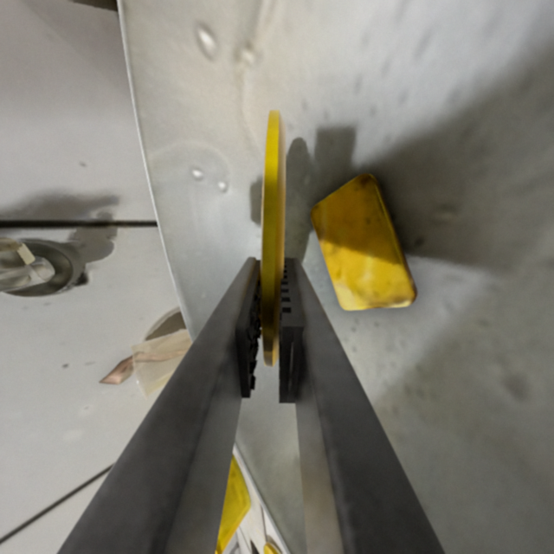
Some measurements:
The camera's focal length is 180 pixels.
(1) Measure the yellow sponge located at (360, 220) to the plain yellow lid located at (274, 258), straight line. Round it. Reply in plain English.
Solution: distance from the yellow sponge located at (360, 220) to the plain yellow lid located at (274, 258) is roughly 12 centimeters
(2) please estimate depth for the plain yellow lid located at (274, 258)
Round it. Reply in plain English.
Solution: The distance from the camera to the plain yellow lid located at (274, 258) comes out to 5 centimeters.
(3) How far off is pixel (428, 143) from whoever took this picture? Round it. Reply in plain English.
Solution: In camera coordinates, pixel (428, 143) has a depth of 10 centimeters.
(4) Can you tell me which is farther away, the yellow sponge located at (360, 220) or pixel (10, 211)? Reply in plain English.
Solution: Ranking the yellow sponge located at (360, 220) and pixel (10, 211) by depth, the farther comes out as pixel (10, 211).
(5) Camera distance of pixel (456, 235)? Round it. Reply in plain English.
Solution: In camera coordinates, pixel (456, 235) has a depth of 11 centimeters.
